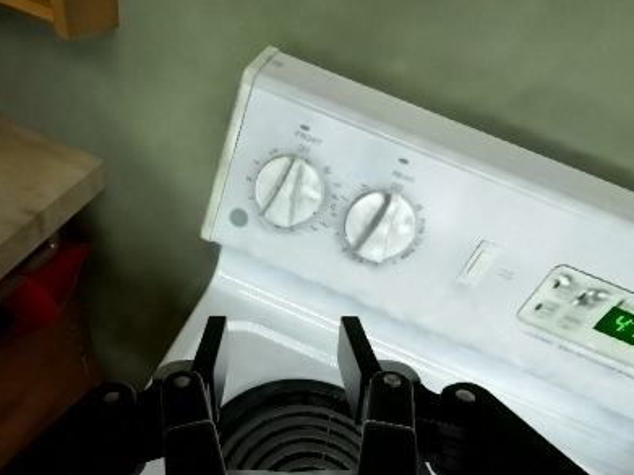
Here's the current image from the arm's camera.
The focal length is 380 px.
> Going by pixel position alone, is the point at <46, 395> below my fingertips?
Yes.
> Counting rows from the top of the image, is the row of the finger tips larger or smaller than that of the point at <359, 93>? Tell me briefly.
The row number is larger for the finger tips.
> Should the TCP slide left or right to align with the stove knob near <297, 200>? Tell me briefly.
Looks like right.
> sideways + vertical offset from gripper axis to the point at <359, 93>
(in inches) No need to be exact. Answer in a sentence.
The in-plane displacement from the gripper axis to the point at <359, 93> amounts to 2 inches to the right and 4 inches up.
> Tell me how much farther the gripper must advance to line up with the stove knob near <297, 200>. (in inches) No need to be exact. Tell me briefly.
Approx. 6 inches.
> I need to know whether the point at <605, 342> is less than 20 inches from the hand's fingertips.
yes
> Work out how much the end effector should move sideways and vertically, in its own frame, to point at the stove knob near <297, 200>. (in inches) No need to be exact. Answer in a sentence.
It's 1 inch to the right and 1 inch up in the gripper's frame.
